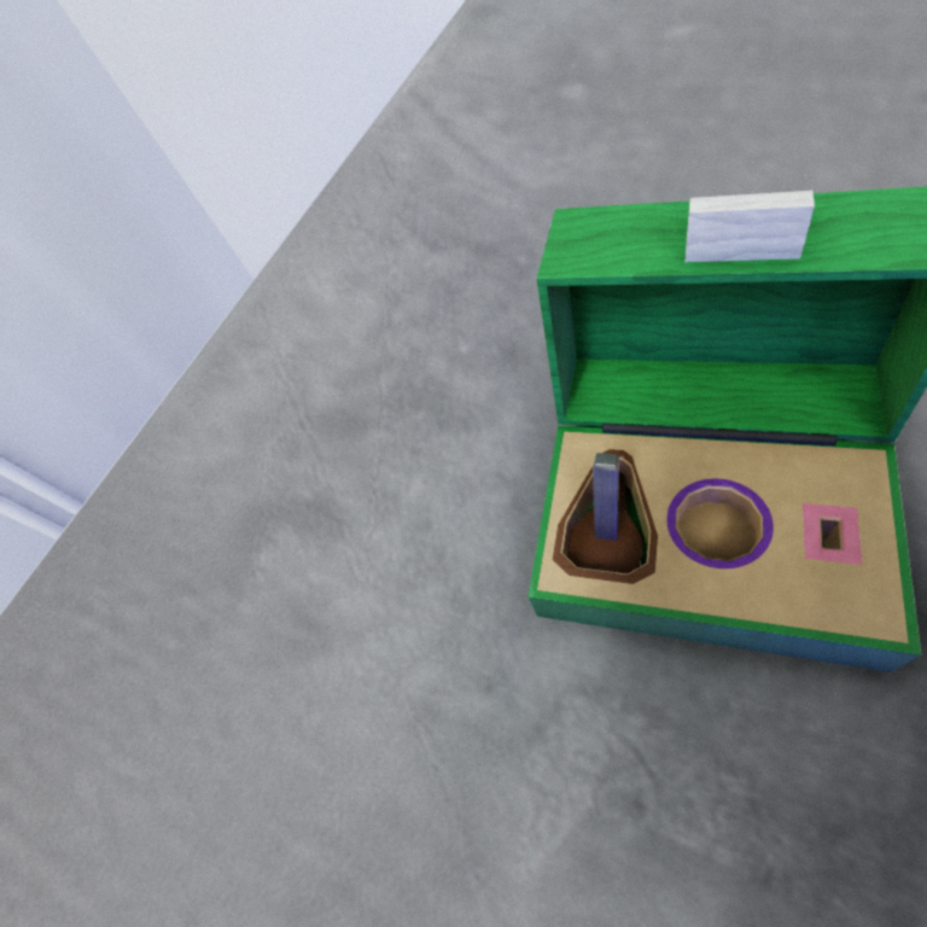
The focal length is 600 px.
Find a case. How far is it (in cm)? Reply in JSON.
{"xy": [742, 478], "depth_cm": 21.2}
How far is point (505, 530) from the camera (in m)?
0.250
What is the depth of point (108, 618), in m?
0.276
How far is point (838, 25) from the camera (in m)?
0.366
